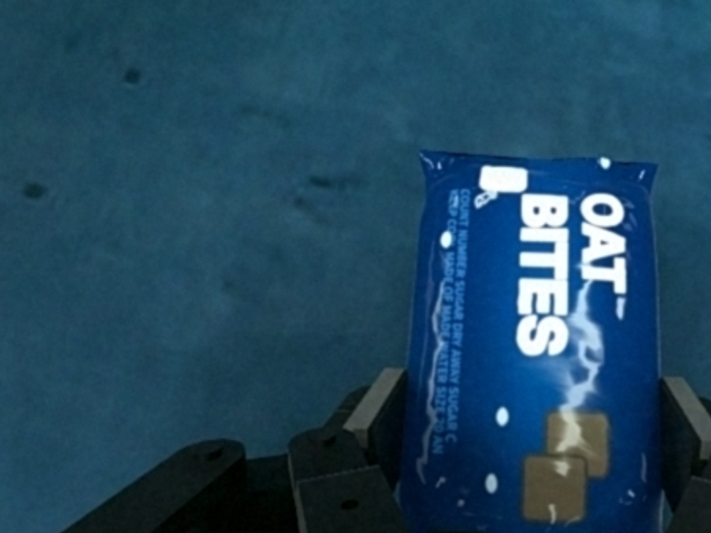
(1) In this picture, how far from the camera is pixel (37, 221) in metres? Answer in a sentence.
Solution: Looking through the camera, pixel (37, 221) is about 0.279 meters away.
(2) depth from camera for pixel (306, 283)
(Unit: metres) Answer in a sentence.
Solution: Seen from the camera, pixel (306, 283) lies at a depth of 0.240 meters.
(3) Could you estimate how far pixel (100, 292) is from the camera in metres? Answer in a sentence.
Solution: Relative to the camera, pixel (100, 292) sits at a depth of 0.261 meters.
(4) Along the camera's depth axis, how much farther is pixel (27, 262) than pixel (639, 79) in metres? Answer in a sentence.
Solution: Along the depth axis, pixel (27, 262) lies beyond pixel (639, 79) by 0.046 meters.
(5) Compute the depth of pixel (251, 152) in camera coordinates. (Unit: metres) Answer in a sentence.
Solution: The z-distance from the camera to pixel (251, 152) is 0.264 meters.
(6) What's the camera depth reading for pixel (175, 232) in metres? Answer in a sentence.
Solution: From the lens, pixel (175, 232) is about 0.261 meters away.
